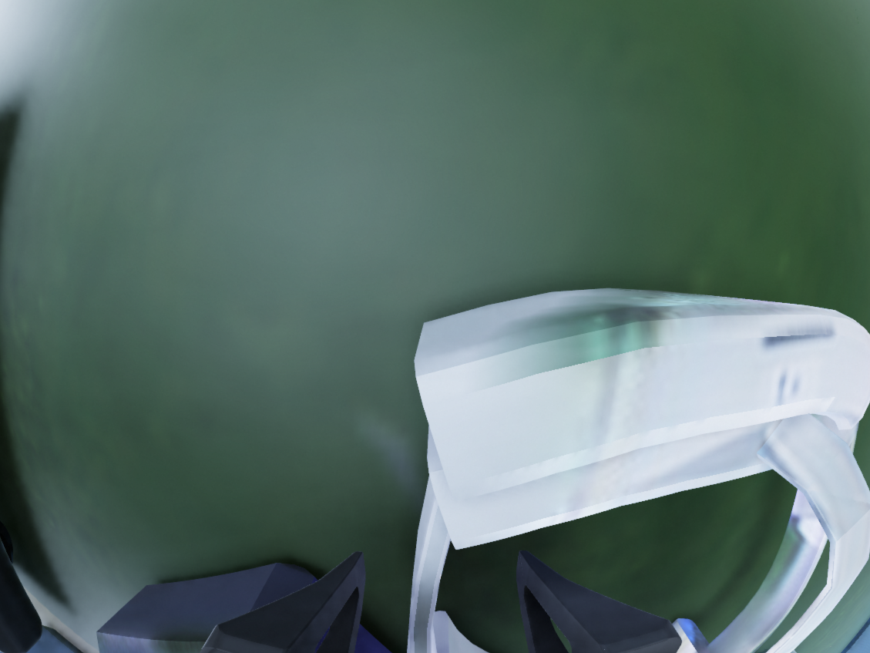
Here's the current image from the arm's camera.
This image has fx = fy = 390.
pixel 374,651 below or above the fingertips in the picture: below
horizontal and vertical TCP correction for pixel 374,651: 1.4 inches to the left, 3.5 inches down
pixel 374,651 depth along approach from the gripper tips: 0.7 inches
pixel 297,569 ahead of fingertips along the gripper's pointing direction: 1.1 inches
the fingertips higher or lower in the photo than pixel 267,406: lower
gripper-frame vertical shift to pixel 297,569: 1.4 inches down
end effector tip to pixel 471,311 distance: 3.9 inches
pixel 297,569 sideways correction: 2.8 inches to the left
